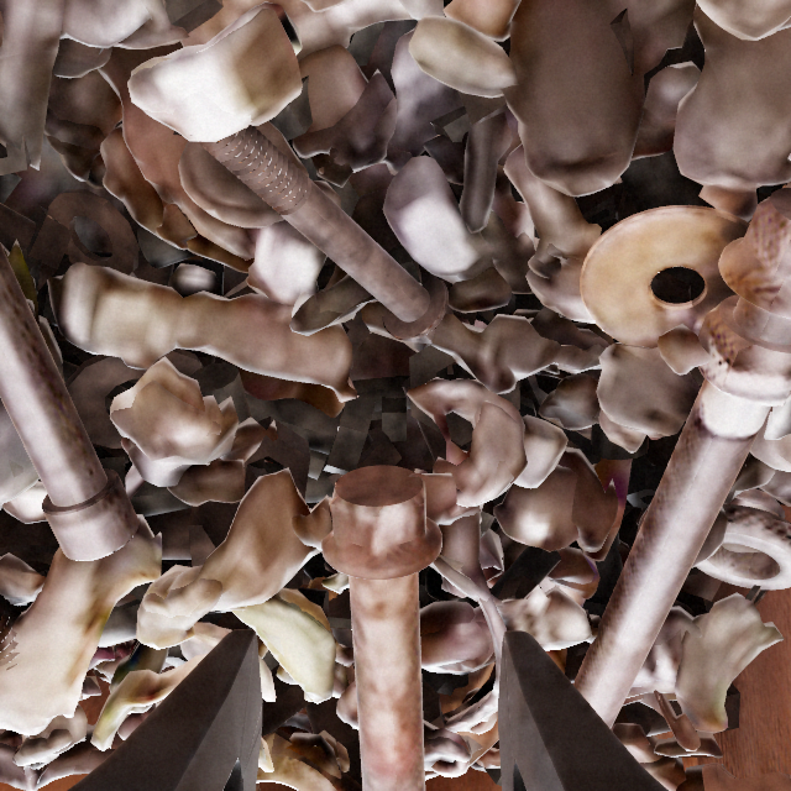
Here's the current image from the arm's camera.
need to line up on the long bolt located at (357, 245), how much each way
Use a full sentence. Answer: You point straight at the long bolt located at (357, 245) after moving 0.4 centimeters to the left and 4.1 centimeters up.
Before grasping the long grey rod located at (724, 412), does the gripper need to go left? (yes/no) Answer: No.
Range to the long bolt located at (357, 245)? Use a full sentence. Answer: Measured from the camera, the long bolt located at (357, 245) is 12.7 centimeters away.
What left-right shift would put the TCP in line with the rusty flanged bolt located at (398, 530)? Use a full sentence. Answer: Laterally, the rusty flanged bolt located at (398, 530) lies away from the gripper tips by 0.2 centimeters to the right.
